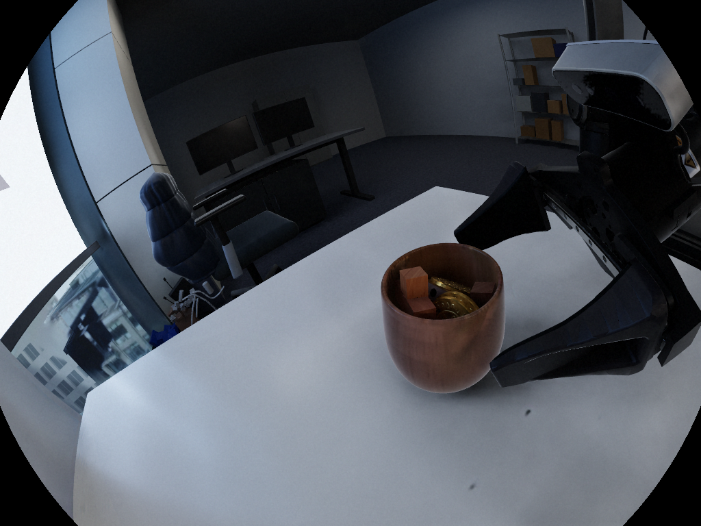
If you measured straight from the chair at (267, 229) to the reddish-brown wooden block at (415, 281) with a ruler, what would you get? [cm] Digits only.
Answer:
126.4
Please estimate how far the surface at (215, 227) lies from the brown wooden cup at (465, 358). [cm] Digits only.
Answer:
110.7
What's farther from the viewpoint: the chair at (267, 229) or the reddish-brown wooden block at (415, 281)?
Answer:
chair
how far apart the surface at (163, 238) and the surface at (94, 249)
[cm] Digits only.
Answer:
83.4
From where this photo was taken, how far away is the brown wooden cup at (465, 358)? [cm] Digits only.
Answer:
11.3
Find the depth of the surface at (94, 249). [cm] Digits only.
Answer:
108.1
